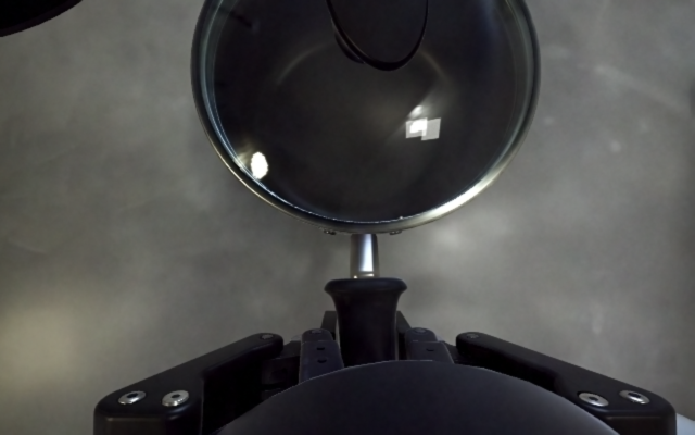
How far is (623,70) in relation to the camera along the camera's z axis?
245 mm

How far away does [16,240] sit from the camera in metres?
0.220

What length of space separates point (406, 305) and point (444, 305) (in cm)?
2.7

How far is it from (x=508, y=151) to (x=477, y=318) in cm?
12.6

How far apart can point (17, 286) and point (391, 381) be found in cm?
29.6

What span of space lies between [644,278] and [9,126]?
0.473 meters

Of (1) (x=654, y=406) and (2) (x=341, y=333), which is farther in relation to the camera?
(2) (x=341, y=333)

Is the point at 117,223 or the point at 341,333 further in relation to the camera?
the point at 117,223

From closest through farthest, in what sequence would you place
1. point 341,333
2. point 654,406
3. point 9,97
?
point 654,406, point 341,333, point 9,97

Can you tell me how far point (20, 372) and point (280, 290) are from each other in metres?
0.179

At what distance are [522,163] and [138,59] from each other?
30.0 cm

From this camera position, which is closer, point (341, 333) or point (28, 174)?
point (341, 333)

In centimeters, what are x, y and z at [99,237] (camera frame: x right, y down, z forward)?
(-17.5, 1.4, 22.1)

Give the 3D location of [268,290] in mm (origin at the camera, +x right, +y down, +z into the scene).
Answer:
(-55, 51, 218)

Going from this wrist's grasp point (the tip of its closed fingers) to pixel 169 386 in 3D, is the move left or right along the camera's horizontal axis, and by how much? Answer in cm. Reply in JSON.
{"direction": "left", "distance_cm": 5.3}

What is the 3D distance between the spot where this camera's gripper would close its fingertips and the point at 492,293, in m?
0.108

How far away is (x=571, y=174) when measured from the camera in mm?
233

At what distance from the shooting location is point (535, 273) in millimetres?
223

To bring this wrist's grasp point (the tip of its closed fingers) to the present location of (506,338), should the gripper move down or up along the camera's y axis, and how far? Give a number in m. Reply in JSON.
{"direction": "down", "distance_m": 0.024}

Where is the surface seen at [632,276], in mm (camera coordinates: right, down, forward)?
(204, 42, 224)

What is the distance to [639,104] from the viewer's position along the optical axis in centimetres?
24.1

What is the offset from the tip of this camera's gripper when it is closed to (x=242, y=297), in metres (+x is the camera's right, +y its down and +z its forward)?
(-0.081, -0.004, 0.051)

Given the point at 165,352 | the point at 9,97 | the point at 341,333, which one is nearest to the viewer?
the point at 341,333

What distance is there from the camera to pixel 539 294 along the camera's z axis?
0.222m

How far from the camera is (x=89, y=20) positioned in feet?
0.794

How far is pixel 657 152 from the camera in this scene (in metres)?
0.237

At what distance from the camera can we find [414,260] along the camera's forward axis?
22.3cm
